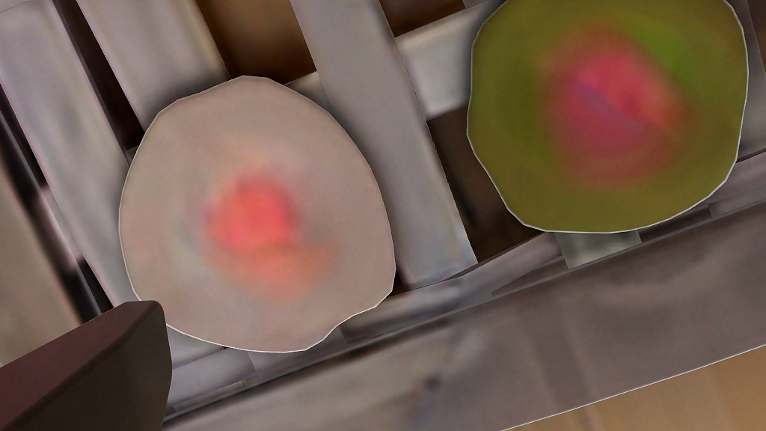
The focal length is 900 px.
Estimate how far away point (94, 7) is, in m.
0.199
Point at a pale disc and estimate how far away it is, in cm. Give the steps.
Location: (260, 209)
Endpoints: (201, 92), (297, 351)
Apparent size = √((297 − 201)² + (351 − 92)²) = 276 px
Physical size ≈ 6.5 cm
Distance = focal length × physical size ÷ apparent size = 900 × 6.5 ÷ 276 = 21.2 cm
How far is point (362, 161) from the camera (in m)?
0.199
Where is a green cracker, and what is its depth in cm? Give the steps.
Location: (552, 147)
Endpoints: (467, 116), (743, 116)
Apparent size = 743 − 467 = 276 px
Physical size ≈ 5.9 cm
Distance = focal length × physical size ÷ apparent size = 900 × 5.9 ÷ 276 = 19.2 cm
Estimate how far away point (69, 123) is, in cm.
20.6
